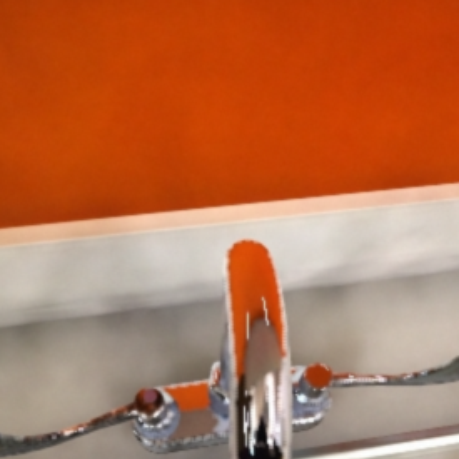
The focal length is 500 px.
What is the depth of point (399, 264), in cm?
39.5
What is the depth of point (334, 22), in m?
0.214
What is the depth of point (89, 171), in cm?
26.9
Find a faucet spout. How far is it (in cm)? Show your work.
Pixel: (244, 304)
Endpoints: (229, 400), (292, 401)
Size in the image = sqrt((292 - 229)**2 + (401 - 400)**2) = 63 px
Physical size ~ 1.6 cm
Depth = focal length * physical size / size in the image = 500 * 1.6 / 63 = 12.7 cm
